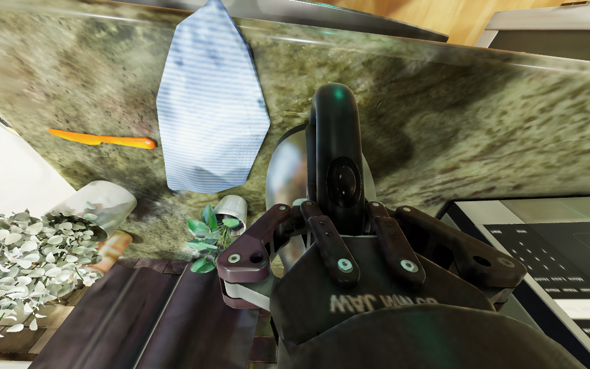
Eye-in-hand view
Prompt: Work out which of the bushy potted plant @ (x=93, y=205) and the spot at (x=468, y=114) is closer to the camera.
Response: spot at (x=468, y=114)

Prompt: camera to the light blue cloth @ (x=193, y=93) longer than camera to the spot at (x=230, y=354)? Reply YES or NO.
Response: NO

Prompt: What's the z-distance of the small green potted plant @ (x=224, y=225) from the camera (centimetres)? Leave out the unit.
Response: 35.2

Prompt: If I drew a straight line from the spot at (x=154, y=73) to the light blue cloth @ (x=193, y=93), how long would it be (centimetres)? Leave out the unit.
Response: 6.1

